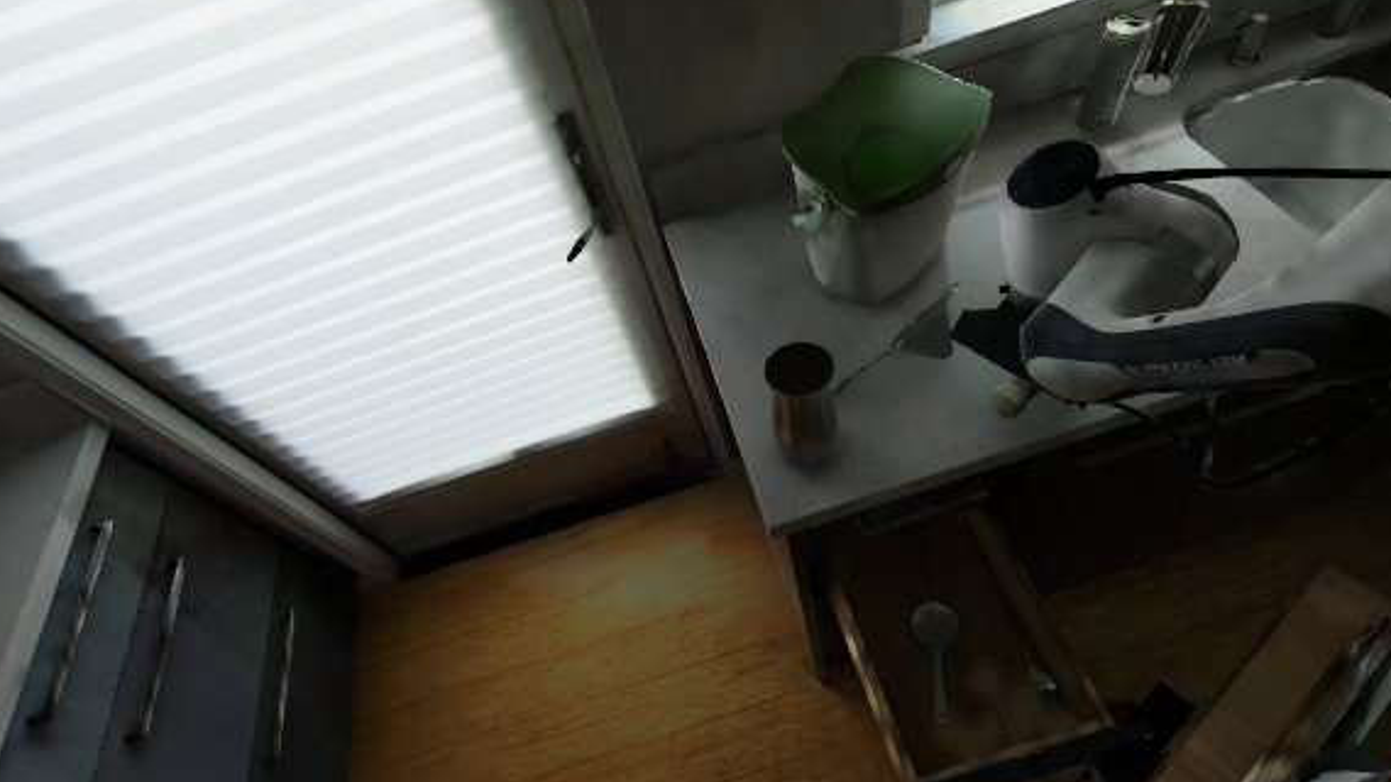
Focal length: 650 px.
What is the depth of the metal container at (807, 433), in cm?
74.3
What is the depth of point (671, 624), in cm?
171.0
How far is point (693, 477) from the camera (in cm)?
193.2
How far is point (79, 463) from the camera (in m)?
1.14
